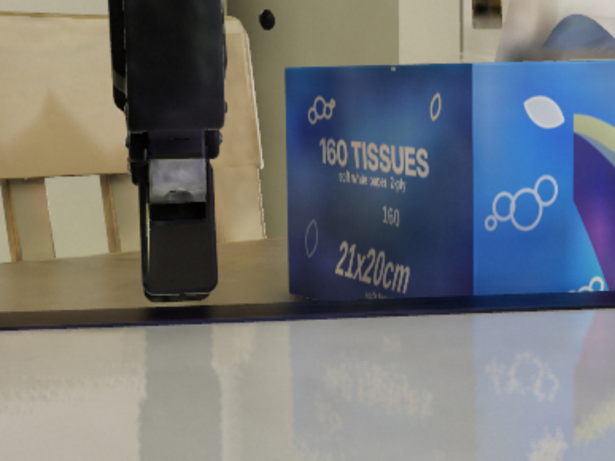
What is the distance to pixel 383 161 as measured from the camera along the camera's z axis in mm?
503

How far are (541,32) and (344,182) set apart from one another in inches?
3.60

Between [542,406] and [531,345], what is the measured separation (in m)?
0.07

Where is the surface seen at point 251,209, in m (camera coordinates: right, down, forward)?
(-0.034, -0.013, 0.833)

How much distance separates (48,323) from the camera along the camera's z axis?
1.381 ft

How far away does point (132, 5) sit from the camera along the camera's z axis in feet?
1.22

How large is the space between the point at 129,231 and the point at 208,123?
42.4 centimetres

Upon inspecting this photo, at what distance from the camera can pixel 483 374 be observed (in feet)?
1.14

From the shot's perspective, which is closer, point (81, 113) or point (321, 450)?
point (321, 450)

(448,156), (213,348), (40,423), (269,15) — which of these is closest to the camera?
(40,423)

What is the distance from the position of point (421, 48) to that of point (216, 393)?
2.02 m

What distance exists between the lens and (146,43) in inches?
14.71

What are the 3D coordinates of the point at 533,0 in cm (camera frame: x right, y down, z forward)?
(8.2, -8.4, 50.6)

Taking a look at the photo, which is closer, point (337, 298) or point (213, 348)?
point (213, 348)

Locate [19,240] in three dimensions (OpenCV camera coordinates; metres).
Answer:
(-0.160, 0.006, 0.758)

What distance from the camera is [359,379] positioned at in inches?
13.57

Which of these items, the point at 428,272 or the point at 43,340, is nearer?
the point at 43,340

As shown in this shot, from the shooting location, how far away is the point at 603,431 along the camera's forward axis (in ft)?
0.96

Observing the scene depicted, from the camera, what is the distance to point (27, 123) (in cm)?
76.1

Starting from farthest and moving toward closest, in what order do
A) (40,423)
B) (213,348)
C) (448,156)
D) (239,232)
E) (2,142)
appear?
1. (239,232)
2. (2,142)
3. (448,156)
4. (213,348)
5. (40,423)

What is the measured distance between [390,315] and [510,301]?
42 millimetres

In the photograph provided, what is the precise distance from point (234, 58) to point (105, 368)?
499 mm

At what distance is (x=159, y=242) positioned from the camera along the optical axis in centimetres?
40.1
